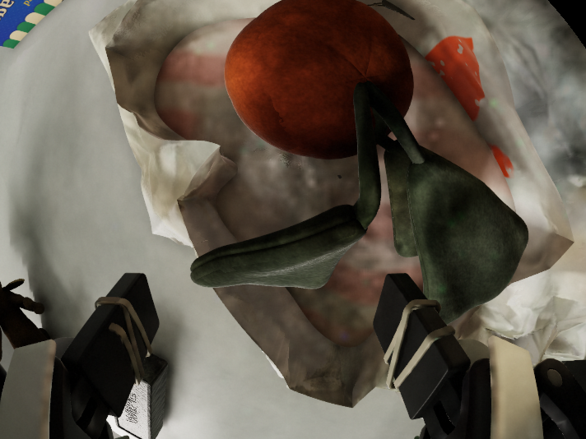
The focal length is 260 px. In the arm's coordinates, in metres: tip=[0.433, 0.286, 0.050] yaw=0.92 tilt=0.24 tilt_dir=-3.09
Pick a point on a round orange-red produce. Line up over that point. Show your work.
Round orange-red produce: pixel (347, 52)
Where the gripper would land: (271, 276)
Offset right in the picture ≈ 0.025 m
Offset up in the picture ≈ 0.077 m
Picture right, in the arm's axes = (cos(yaw), sin(yaw)) = (cos(0.92), sin(0.92)) = (0.606, 0.796)
Picture up, in the arm's axes = (-sin(yaw), cos(yaw)) = (-0.796, 0.606)
Move = offset right × picture right + offset up × picture up = 0.025 × (0.606, 0.796) + 0.077 × (-0.796, 0.606) = (-0.046, 0.067) m
Target = tip + move = (0.433, 0.286) + (-0.046, 0.067) = (0.387, 0.353) m
Length of the move = √((-0.046)² + 0.067²) = 0.081 m
Lined up to begin with (within 0.02 m)? 0.081 ≥ 0.02, so no
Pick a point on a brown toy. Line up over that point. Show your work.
Brown toy: pixel (1, 306)
Where the gripper would land: (271, 276)
Offset right in the picture ≈ -0.306 m
Offset up in the picture ≈ -0.070 m
Picture right, in the arm's axes = (cos(yaw), sin(yaw)) = (cos(0.92), sin(0.92)) = (0.606, 0.796)
Picture up, in the arm's axes = (-sin(yaw), cos(yaw)) = (-0.796, 0.606)
Move = offset right × picture right + offset up × picture up = -0.306 × (0.606, 0.796) + (-0.070) × (-0.796, 0.606) = (-0.130, -0.286) m
Target = tip + move = (0.433, 0.286) + (-0.130, -0.286) = (0.303, 0.000) m
Length of the move = √((-0.130)² + (-0.286)²) = 0.314 m
Lined up to begin with (within 0.02 m)? 0.314 ≥ 0.02, so no
